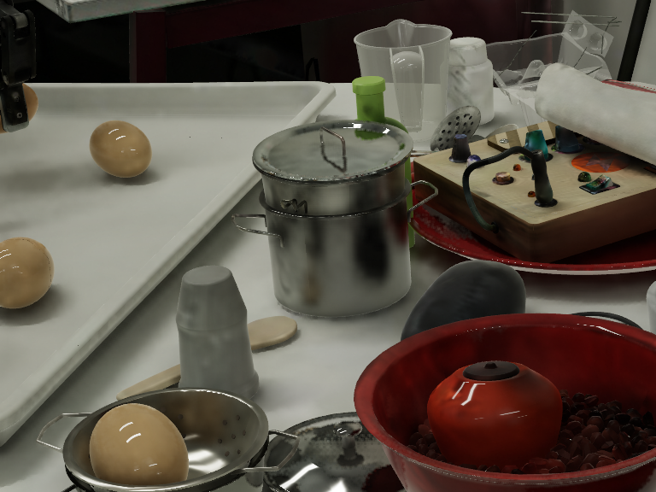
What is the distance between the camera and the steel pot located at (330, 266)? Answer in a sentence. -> The camera sees the steel pot located at (330, 266) at a depth of 853 millimeters.
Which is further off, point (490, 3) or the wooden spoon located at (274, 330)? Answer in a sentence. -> Of point (490, 3) and the wooden spoon located at (274, 330), the one farther from the camera is point (490, 3).
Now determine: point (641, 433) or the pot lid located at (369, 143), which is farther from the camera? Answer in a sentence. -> Depth comparison of point (641, 433) and the pot lid located at (369, 143): the farther is the pot lid located at (369, 143).
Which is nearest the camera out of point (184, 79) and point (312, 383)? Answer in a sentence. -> Weighing point (184, 79) against point (312, 383) for camera distance, the nearer is point (312, 383).
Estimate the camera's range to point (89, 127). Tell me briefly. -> The scene depth at point (89, 127) is 1295 millimeters.
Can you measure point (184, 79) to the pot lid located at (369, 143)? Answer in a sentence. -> A string stretched from point (184, 79) to the pot lid located at (369, 143) would measure 1899 millimeters.
